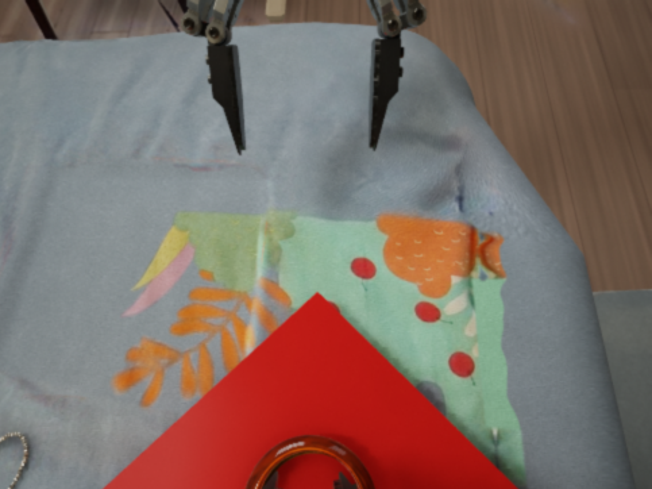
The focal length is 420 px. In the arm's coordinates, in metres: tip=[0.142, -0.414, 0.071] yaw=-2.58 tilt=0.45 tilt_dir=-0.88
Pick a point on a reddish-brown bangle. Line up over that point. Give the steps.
Reddish-brown bangle: at (288, 450)
Spot straight below the gripper: (315, 466)
Gap right in the image ≈ -0.014 m
Gap up in the image ≈ 0.010 m
Image right, in the arm's axes = (cos(yaw), sin(yaw)) = (cos(-2.58), sin(-2.58)) = (-0.846, -0.533)
Image up, in the arm's axes = (-sin(yaw), cos(yaw)) = (0.533, -0.846)
Move = gap right × image right + gap up × image up = -0.014 × (-0.846, -0.533) + 0.010 × (0.533, -0.846) = (0.017, -0.001) m
Target = tip + move = (0.142, -0.414) + (0.017, -0.001) = (0.159, -0.415) m
Distance to move = √(0.017² + (-0.001)²) = 0.017 m
Lined up already (within 0.02 m)? 0.017 < 0.02, so yes
